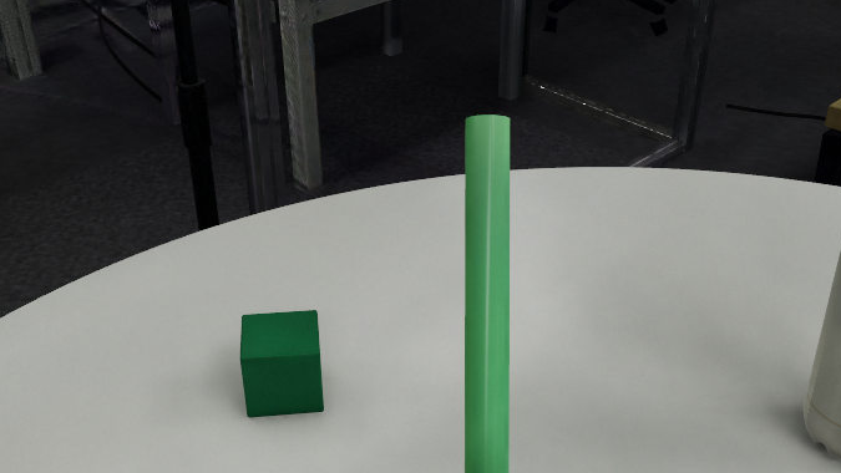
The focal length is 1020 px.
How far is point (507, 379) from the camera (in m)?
0.183
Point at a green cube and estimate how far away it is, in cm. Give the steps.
Location: (269, 347)
Edges: (277, 312), (284, 414)
Size in the image = √((284 − 277)² + (414 − 312)²) = 102 px
True size ≈ 6.7 cm
Distance from the camera = focal length × true size / size in the image = 1020 × 6.7 / 102 = 67.0 cm
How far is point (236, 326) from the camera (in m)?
0.745
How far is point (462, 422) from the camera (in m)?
0.662
